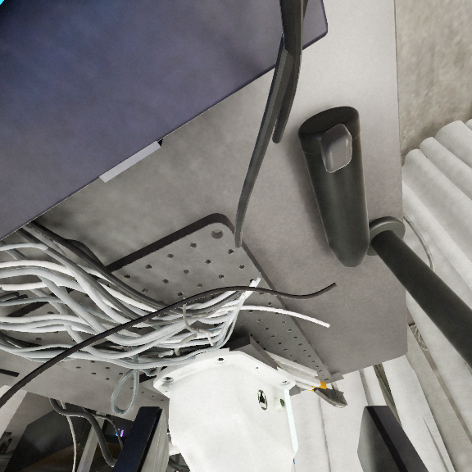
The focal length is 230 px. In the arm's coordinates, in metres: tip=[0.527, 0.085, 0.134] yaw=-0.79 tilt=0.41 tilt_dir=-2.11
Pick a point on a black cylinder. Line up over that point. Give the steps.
Black cylinder: pixel (340, 131)
Spot straight below the gripper: (234, 193)
Error right in the picture ≈ 0.060 m
Error up in the picture ≈ 0.062 m
Picture right, in the arm's axes = (cos(yaw), sin(yaw)) = (cos(-0.79), sin(-0.79)) = (0.704, -0.710)
Picture up, in the arm's axes = (-sin(yaw), cos(yaw)) = (0.710, 0.704)
Move = error right × picture right + error up × picture up = 0.060 × (0.704, -0.710) + 0.062 × (0.710, 0.704) = (0.086, 0.001) m
New position = tip + move = (0.527, 0.085) + (0.086, 0.001) = (0.613, 0.086) m
Length of the move = √(0.086² + 0.001²) = 0.086 m
Lined up before the move (within 0.02 m)? 0.086 ≥ 0.02, so no
